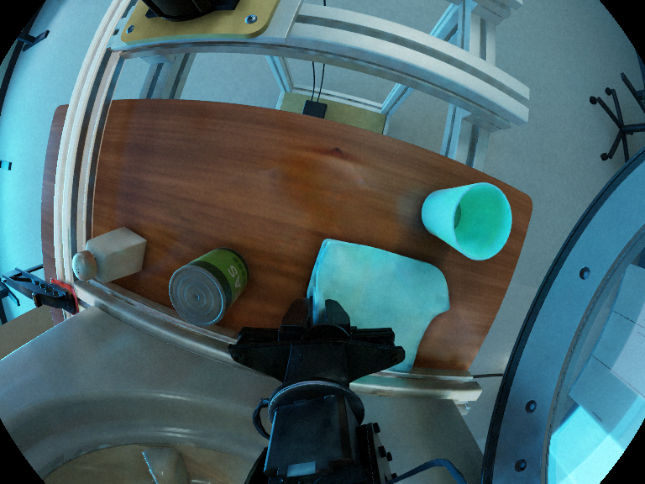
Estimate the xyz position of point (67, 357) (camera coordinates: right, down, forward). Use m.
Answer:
(-0.194, 0.088, 0.107)

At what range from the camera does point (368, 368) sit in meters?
0.131

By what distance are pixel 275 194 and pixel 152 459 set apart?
23.4 cm

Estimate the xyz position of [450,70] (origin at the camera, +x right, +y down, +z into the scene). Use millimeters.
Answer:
(95, -127, 140)

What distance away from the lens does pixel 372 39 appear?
13.8 cm

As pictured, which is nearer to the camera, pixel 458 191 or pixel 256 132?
pixel 458 191

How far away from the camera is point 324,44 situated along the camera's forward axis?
0.143m

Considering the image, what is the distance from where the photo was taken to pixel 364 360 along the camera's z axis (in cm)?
13.1

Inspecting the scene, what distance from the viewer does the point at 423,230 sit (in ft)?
0.663

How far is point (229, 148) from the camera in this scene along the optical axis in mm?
191

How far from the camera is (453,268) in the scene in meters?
0.208

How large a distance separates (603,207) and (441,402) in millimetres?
204

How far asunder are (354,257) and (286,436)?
0.467ft

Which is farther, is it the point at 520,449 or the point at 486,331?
the point at 486,331

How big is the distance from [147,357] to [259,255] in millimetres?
130

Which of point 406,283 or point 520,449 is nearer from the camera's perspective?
point 520,449

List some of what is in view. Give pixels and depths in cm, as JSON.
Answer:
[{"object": "green can", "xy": [222, 280], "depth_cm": 15.7}, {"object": "turquoise cup", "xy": [464, 219], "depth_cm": 19.1}, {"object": "white shaker", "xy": [107, 256], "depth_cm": 15.5}]

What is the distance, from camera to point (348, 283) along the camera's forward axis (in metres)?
0.197
